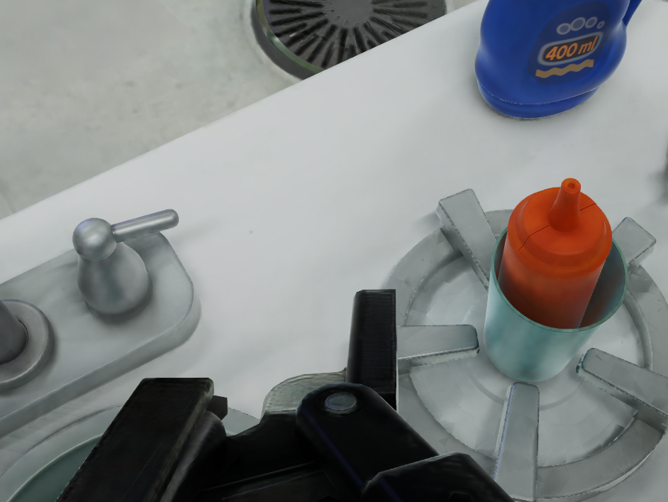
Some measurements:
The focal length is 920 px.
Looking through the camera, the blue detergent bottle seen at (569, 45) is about 0.403 meters away.
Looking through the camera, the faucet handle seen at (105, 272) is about 0.362 meters away.
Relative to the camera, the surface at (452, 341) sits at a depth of 0.371 meters.
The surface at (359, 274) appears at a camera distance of 0.414 meters.
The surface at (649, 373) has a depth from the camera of 0.362 meters.
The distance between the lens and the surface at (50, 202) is 0.434 meters.
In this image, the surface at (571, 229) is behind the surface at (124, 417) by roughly 0.188 meters.
